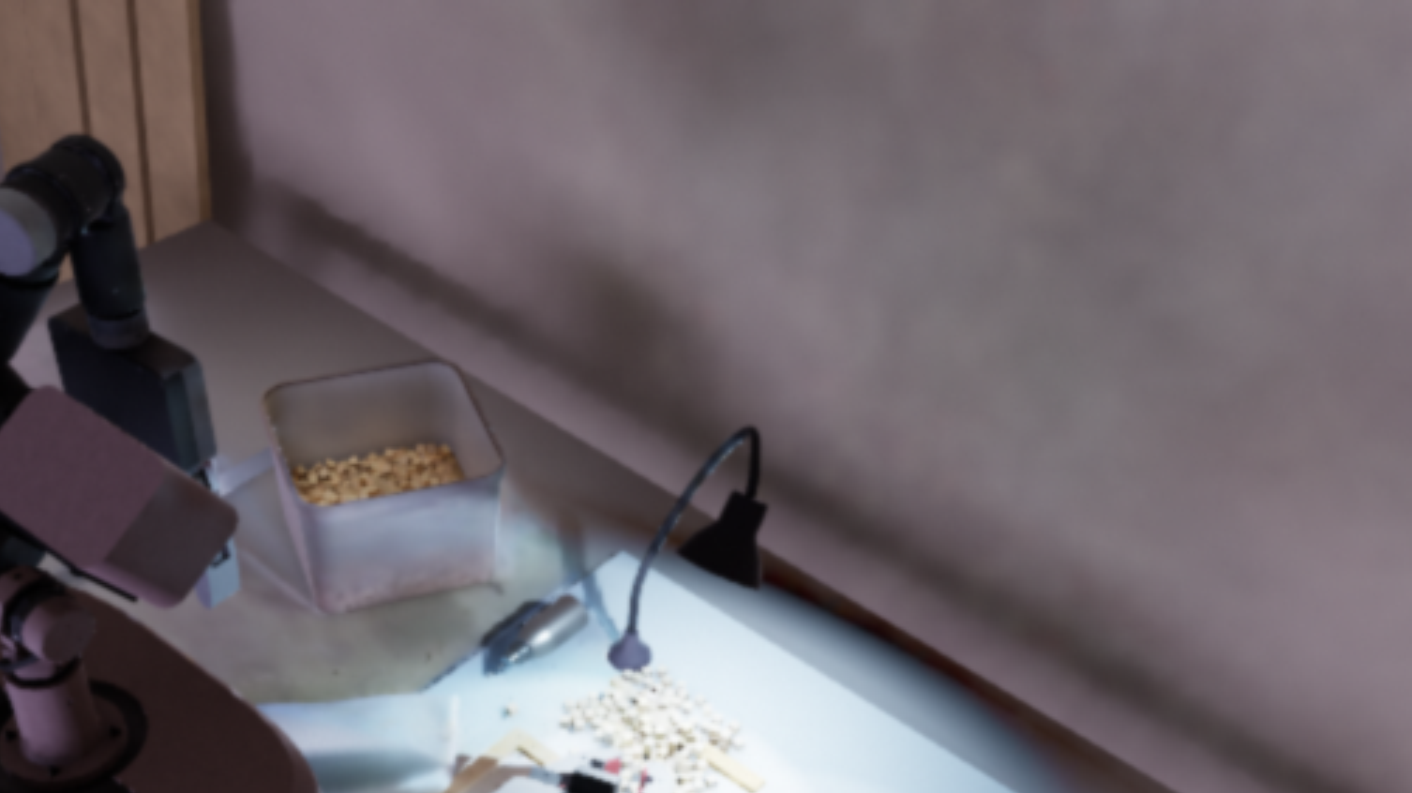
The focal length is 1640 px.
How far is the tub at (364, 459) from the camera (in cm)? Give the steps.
Actual size ≈ 26.9 cm
Edge pixels: (367, 368), (418, 598)
Apparent size = sqrt((418 - 367)^2 + (598 - 368)^2) = 236 px
Depth = focal length * actual size / apparent size = 1640 * 26.9 / 236 = 186.9 cm
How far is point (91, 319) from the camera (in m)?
1.36
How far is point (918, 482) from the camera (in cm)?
197.1
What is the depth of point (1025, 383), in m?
1.80
